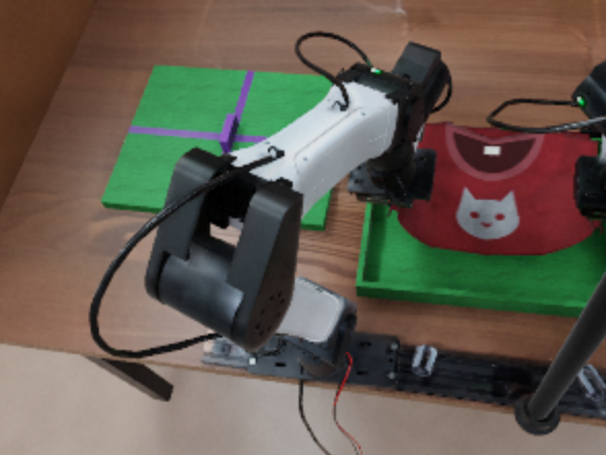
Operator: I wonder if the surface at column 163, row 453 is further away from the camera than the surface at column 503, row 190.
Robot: yes
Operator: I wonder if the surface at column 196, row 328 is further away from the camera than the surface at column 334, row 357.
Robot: yes
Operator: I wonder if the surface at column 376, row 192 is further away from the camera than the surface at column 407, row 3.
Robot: no
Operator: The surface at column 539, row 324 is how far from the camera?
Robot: 78 cm
